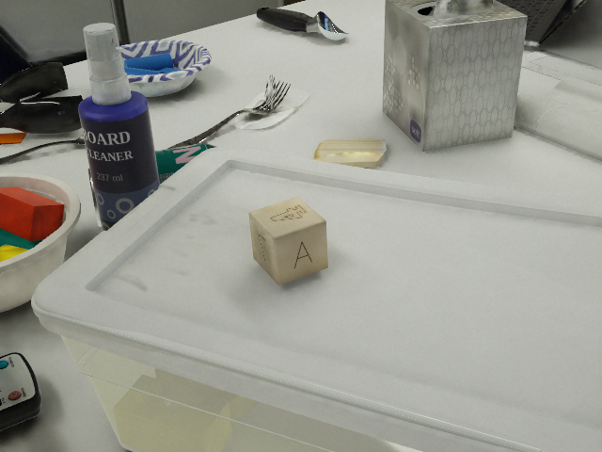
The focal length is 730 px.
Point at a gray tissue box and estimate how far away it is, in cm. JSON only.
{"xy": [461, 53], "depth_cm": 71.4}
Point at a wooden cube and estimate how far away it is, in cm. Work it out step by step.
Location: (276, 242)
Edge pixels: (278, 203), (301, 277)
Size in the image = sqrt((301 - 278)^2 + (277 - 203)^2) = 77 px
Actual size: about 4.1 cm
Distance from the camera = focal length * actual size / size in the image = 730 * 4.1 / 77 = 38.9 cm
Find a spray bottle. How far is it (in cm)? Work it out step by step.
Location: (116, 89)
Edge pixels: (91, 92), (129, 87)
Size in the image = sqrt((129 - 91)^2 + (92 - 87)^2) = 38 px
Actual size: about 2.7 cm
Distance from the camera = focal length * actual size / size in the image = 730 * 2.7 / 38 = 51.9 cm
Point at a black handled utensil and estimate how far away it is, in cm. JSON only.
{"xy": [308, 22], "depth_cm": 110.7}
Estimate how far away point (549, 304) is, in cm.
35.3
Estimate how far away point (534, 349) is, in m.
0.328
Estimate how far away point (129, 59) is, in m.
0.949
